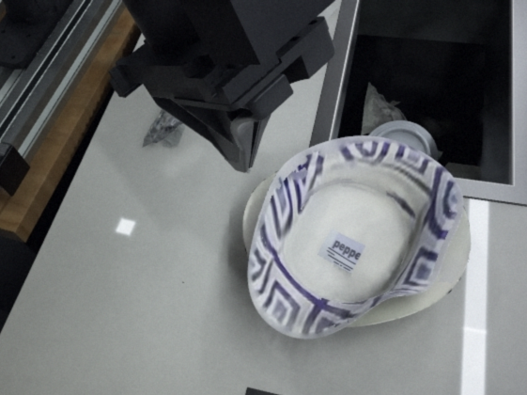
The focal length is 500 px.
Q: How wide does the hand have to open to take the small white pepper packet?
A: Side to side, the width of the small white pepper packet is about 2.8 centimeters.
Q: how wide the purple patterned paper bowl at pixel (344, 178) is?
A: The width of the purple patterned paper bowl at pixel (344, 178) is about 15.9 centimeters.
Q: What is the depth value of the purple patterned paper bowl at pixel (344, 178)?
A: Along the camera's viewing axis, the purple patterned paper bowl at pixel (344, 178) is 38.9 centimeters out.
